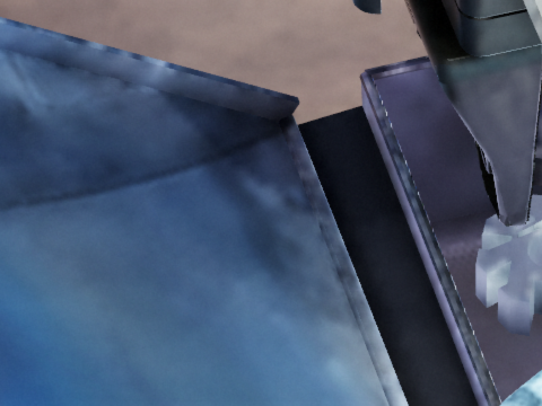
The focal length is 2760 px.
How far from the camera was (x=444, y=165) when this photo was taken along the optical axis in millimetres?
599

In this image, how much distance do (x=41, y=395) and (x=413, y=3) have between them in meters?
0.101

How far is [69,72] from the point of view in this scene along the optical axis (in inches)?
21.60

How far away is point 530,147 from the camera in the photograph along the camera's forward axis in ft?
1.735

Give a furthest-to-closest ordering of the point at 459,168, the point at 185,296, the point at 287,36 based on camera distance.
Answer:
the point at 287,36 → the point at 459,168 → the point at 185,296

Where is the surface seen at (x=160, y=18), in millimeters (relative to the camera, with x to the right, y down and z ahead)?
(-31, -53, 786)

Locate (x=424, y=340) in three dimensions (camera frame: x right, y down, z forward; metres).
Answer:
(0.030, 0.027, 0.538)

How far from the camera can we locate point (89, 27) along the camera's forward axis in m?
0.785

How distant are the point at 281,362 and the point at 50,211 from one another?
0.052 m

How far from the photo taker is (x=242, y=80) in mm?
768

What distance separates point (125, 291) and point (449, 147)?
112mm

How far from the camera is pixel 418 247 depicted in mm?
553

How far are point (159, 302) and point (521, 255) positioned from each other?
107 millimetres

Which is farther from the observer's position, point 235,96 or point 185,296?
point 235,96

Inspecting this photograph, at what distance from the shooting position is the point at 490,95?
0.504 metres

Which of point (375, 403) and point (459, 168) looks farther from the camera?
point (459, 168)

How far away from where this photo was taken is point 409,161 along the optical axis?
595mm
